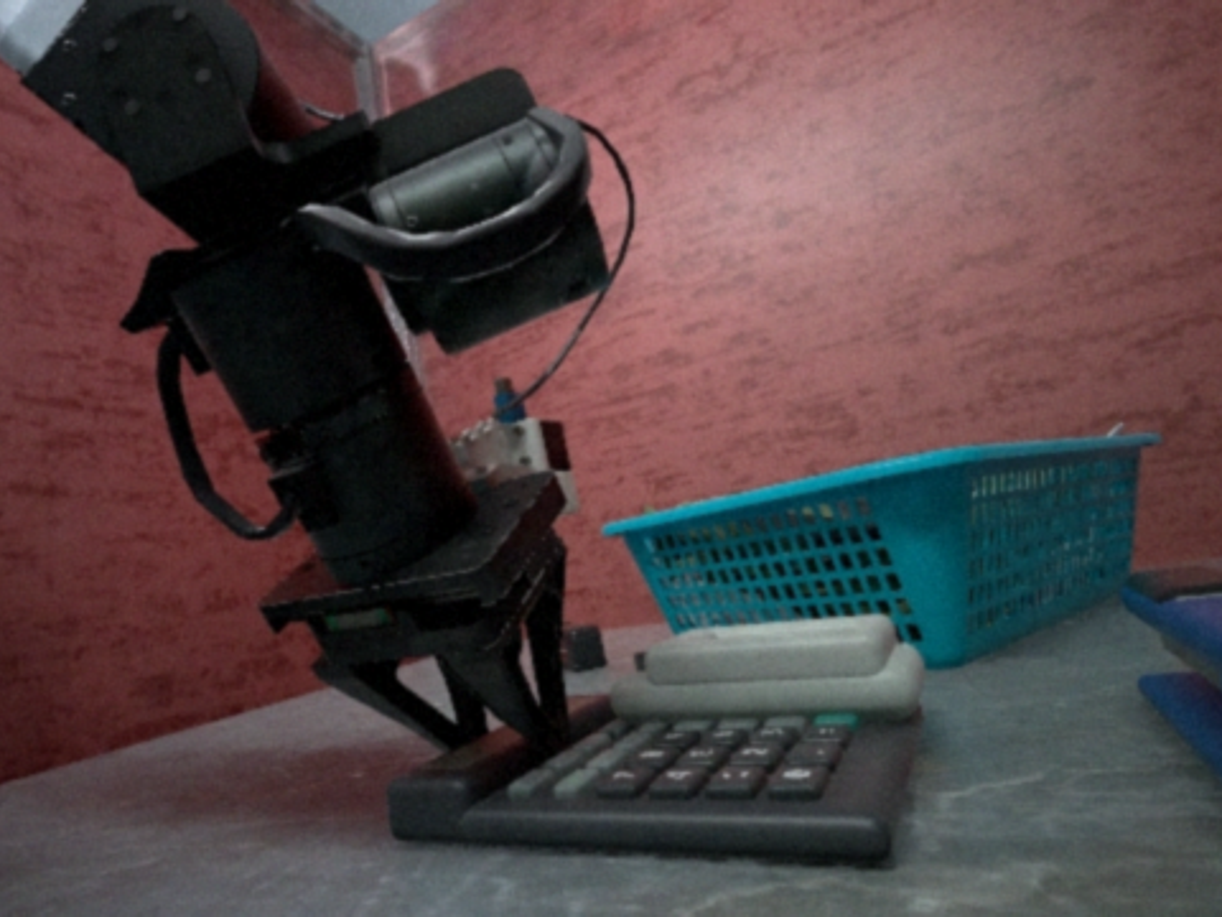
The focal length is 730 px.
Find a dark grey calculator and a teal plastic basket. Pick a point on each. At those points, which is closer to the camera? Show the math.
Dark grey calculator: at (724, 788), depth ≈ 20.3 cm
Teal plastic basket: at (930, 569), depth ≈ 36.1 cm
Compare the depths: 20.3 < 36.1
Closer to the camera: dark grey calculator
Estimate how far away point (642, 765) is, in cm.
23.8
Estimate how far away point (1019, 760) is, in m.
0.230
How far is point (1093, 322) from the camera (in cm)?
69.4
